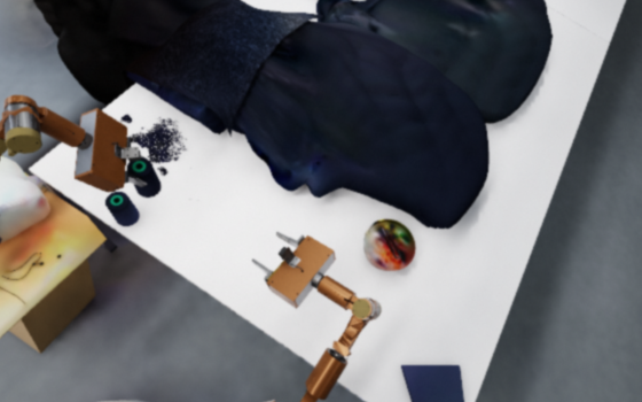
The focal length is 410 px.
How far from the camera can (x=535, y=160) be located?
60.27 inches

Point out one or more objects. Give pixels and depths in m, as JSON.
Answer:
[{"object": "tan cardboard box", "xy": [42, 269], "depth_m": 1.232}, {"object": "dark navy garment", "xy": [234, 53], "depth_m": 1.145}, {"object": "dark navy flat slab", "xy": [436, 388], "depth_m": 1.109}, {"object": "black thread cone", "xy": [135, 167], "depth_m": 0.982}]

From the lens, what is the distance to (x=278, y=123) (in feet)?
4.03

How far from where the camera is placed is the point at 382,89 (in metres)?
1.25

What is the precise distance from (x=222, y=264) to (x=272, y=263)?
0.14 metres

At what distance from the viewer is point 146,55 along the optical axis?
131.4 centimetres

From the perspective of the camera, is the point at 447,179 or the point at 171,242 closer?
the point at 171,242

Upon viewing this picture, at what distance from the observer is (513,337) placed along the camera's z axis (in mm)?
1949

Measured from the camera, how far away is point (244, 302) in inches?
45.26

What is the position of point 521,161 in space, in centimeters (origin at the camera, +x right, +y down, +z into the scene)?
(76.8, -15.1, 151.6)

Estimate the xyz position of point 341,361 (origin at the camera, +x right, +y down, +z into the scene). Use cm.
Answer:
(4.8, 36.2, 92.5)

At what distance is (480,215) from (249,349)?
3.598 feet

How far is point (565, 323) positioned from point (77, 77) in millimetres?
2644

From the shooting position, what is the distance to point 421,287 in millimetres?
1245

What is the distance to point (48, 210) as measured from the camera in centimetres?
128.9

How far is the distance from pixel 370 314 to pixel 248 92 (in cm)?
71.8

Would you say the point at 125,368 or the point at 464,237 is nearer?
the point at 464,237

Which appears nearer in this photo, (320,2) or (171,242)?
(171,242)
